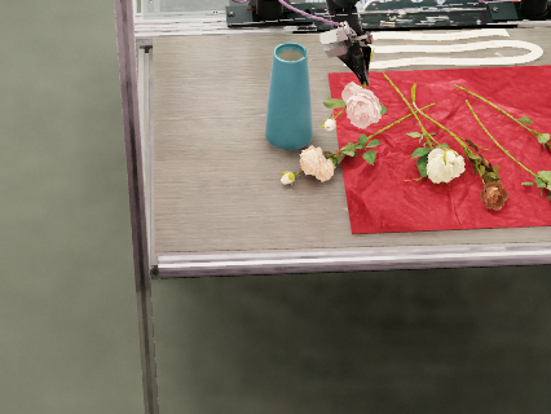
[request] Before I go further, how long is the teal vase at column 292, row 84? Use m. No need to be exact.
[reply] About 0.2 metres.
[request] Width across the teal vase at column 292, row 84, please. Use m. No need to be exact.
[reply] About 0.1 metres.
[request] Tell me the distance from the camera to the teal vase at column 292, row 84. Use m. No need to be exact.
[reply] About 3.4 metres.
